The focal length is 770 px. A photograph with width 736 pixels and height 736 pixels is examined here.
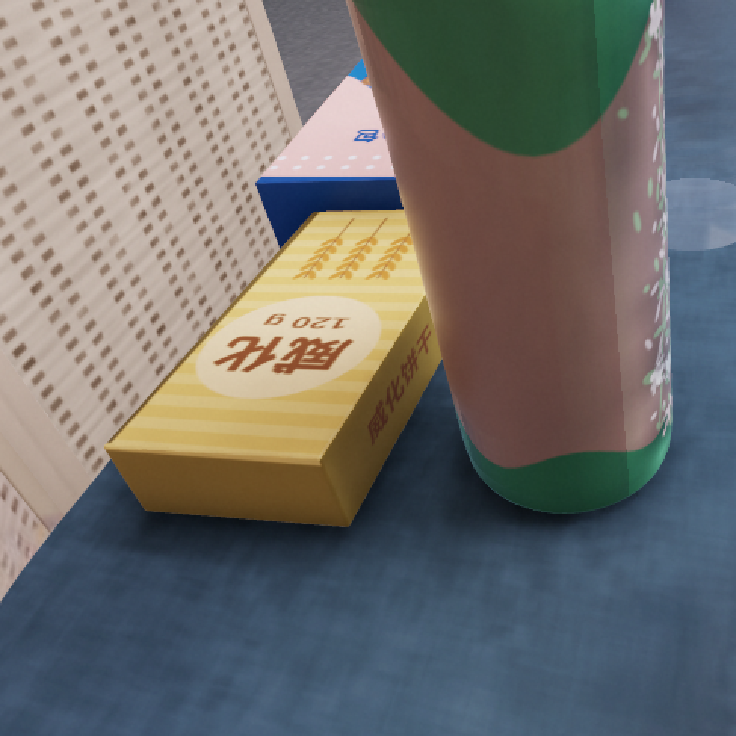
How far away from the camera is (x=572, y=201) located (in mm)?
145

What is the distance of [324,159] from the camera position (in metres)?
0.31

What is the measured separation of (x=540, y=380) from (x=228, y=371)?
0.11 meters

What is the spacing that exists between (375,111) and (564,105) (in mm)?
220

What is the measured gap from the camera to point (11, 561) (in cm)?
58.3

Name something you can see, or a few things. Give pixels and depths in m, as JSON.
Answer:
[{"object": "yellow snack package", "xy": [328, 402], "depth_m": 0.225}, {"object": "drink bottle", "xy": [490, 80], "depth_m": 0.129}]

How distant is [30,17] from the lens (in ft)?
1.90

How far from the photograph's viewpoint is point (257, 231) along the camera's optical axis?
33.92 inches

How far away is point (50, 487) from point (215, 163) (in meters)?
0.33

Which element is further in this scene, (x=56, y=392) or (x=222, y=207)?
(x=222, y=207)

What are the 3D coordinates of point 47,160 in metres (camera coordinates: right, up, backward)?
(-0.241, 0.163, -0.612)

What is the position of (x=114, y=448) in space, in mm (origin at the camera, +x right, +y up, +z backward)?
(-70, -20, -236)

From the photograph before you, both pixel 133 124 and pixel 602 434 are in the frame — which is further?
pixel 133 124

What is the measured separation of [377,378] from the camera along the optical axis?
9.09 inches

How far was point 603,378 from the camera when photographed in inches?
6.98

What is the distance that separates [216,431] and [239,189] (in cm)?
63.7

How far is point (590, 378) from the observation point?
0.18 m
